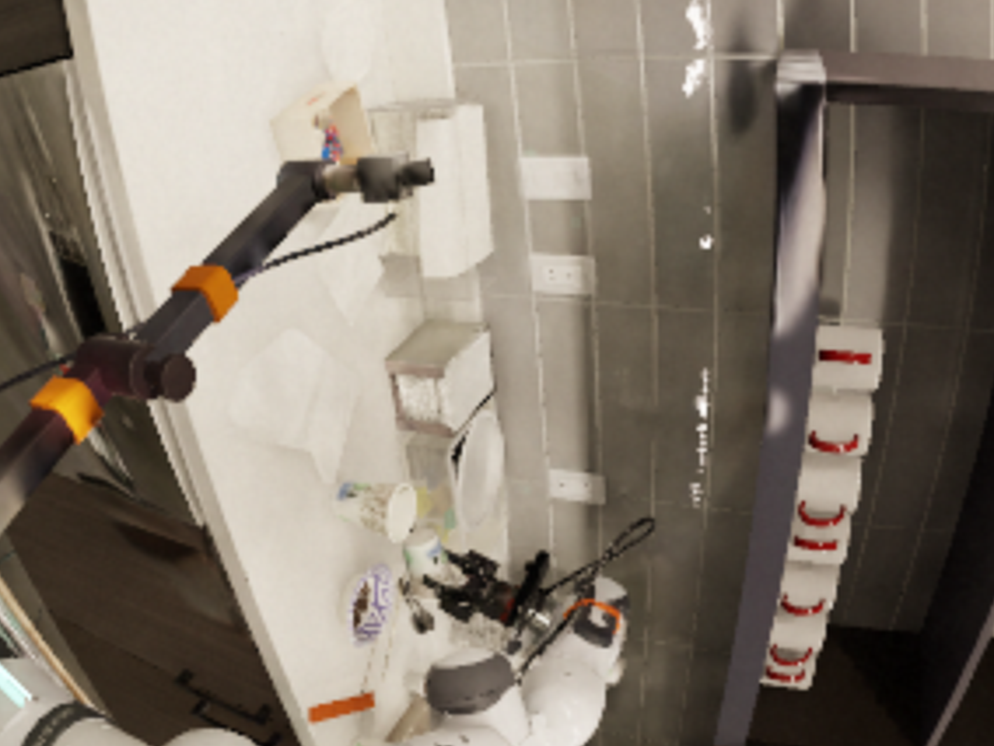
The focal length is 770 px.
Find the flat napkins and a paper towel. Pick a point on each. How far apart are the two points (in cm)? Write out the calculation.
Flat napkins: pixel (351, 292), depth ≈ 115.8 cm
Paper towel: pixel (446, 141), depth ≈ 106.9 cm
Offset in the image plane ≈ 25.5 cm
Depth offset = 115.8 − 106.9 = 8.9 cm
Total distance = √(offset in the image plane² + depth offset²) = √(25.5² + 8.9²) = 27.0 cm
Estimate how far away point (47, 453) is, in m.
0.360
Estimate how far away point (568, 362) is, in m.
1.333
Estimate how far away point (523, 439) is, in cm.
144.7
